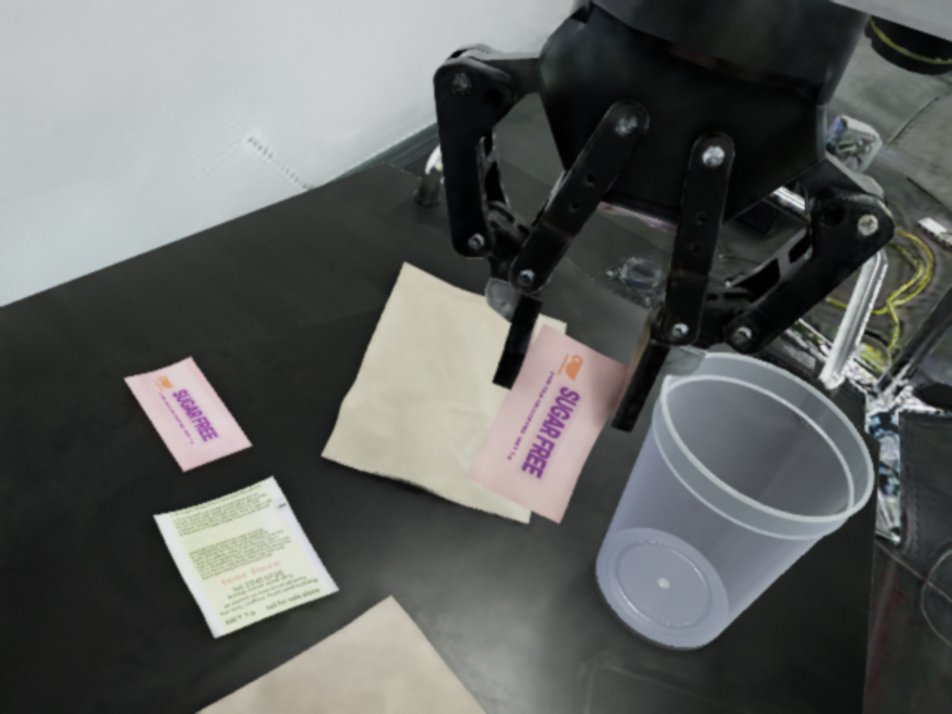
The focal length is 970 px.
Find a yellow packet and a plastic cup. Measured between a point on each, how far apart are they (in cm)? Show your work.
Yellow packet: at (252, 542), depth ≈ 41.4 cm
Plastic cup: at (699, 487), depth ≈ 36.8 cm
Offset across the image ≈ 18.4 cm
Depth offset = 41.4 − 36.8 = 4.6 cm
Distance = √(offset across the image² + depth offset²) = √(18.4² + 4.6²) = 19.0 cm
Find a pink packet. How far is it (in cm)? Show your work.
Location: (563, 432)
Opposite edges: (511, 501), (588, 346)
Apparent span = √((588 − 511)² + (501 − 346)²) = 173 px
True span ≈ 6.1 cm
Depth = focal length × true span / apparent span = 970 × 6.1 / 173 = 34.2 cm
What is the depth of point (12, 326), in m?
0.472
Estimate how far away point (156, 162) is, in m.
1.648
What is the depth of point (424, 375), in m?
0.525
